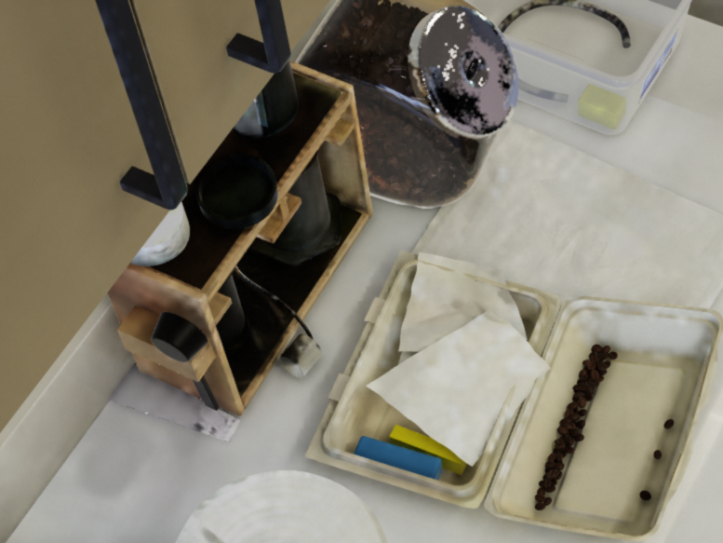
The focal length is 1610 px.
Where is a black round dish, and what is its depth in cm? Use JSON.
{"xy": [227, 196], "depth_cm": 137.8}
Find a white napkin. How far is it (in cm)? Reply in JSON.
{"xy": [445, 374], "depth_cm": 144.4}
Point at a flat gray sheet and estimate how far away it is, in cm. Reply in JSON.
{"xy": [133, 396], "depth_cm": 150.6}
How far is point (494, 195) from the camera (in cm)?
161.4
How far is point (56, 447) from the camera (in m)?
1.452
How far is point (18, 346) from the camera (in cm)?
79.5
